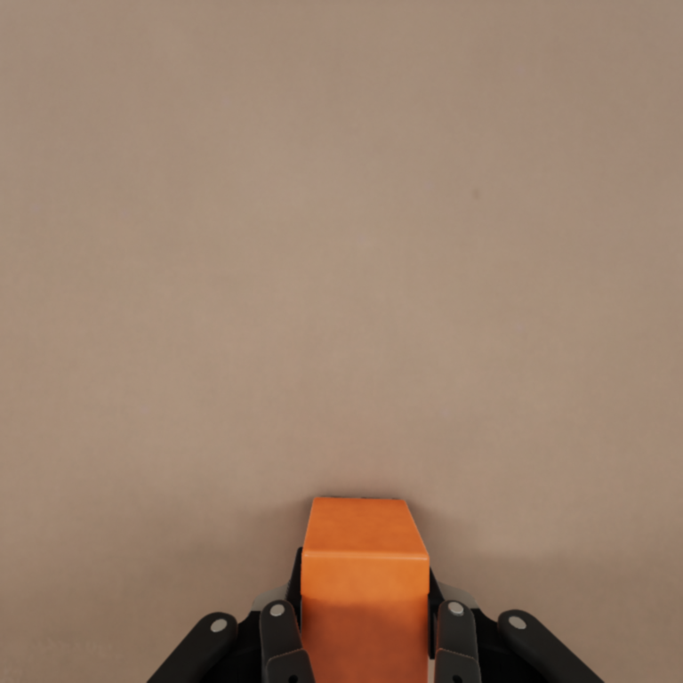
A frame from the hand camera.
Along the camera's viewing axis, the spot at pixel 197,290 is 18.0 centimeters out.
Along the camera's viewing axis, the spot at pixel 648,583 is 16.8 centimeters out.
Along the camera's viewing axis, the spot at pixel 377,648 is 11.9 centimeters out.
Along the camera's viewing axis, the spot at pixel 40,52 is 19.0 centimeters out.
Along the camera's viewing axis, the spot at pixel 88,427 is 17.7 centimeters out.
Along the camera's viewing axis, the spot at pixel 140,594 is 17.2 centimeters out.
